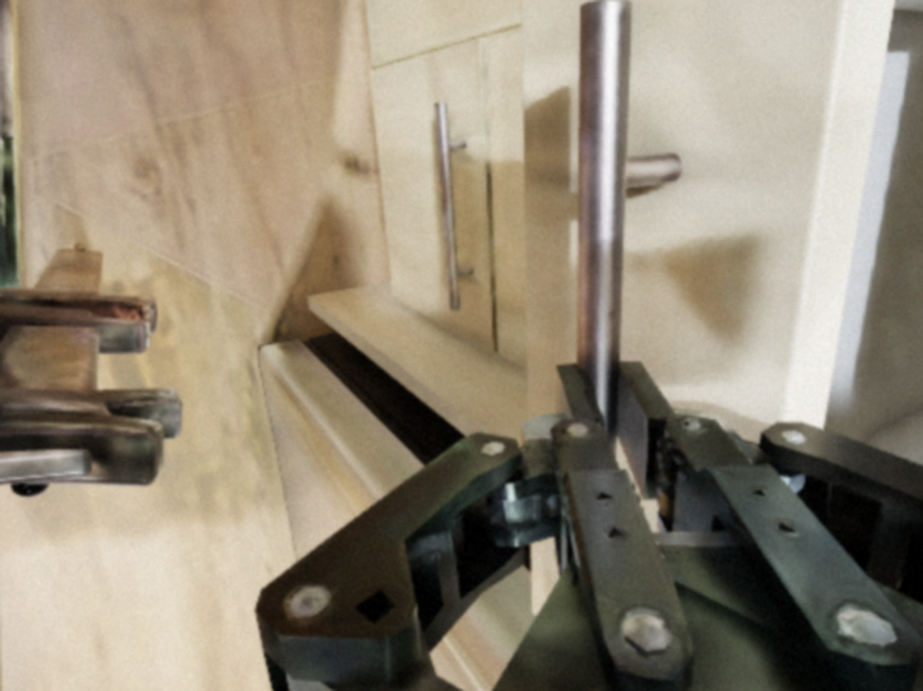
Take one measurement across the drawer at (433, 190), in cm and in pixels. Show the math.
Physical size ≈ 29.9 cm
Endpoints: (428, 52), (438, 321)
Size in pixels = √((438 - 428)² + (321 - 52)²) = 269 px
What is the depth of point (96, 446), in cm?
9.0
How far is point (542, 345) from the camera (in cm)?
23.2
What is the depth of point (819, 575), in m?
0.08
